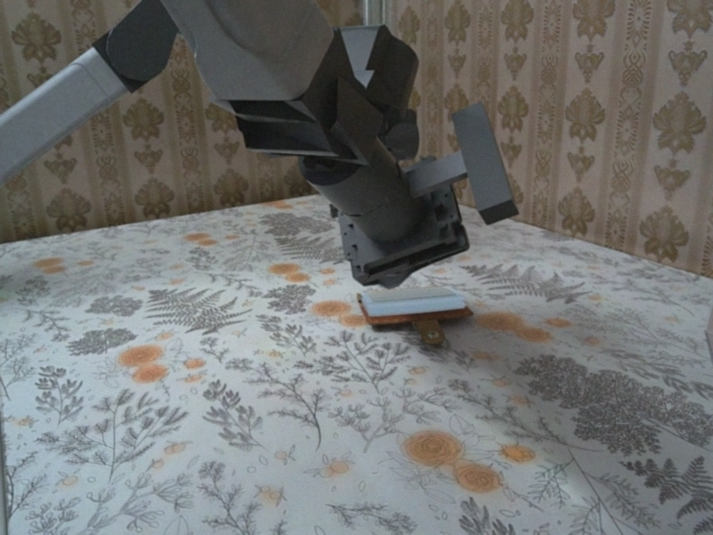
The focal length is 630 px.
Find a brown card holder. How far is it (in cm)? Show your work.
Position in the image: (410, 310)
Endpoints: (366, 320), (473, 312)
Span in the image = √((473 − 366)² + (320 − 312)²) = 107 px
Actual span ≈ 10.4 cm
Distance from the camera = focal length × actual span / span in the image = 630 × 10.4 / 107 = 61.2 cm
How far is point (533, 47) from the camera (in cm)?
92.2
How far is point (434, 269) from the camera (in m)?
0.765
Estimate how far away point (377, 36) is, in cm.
43.2
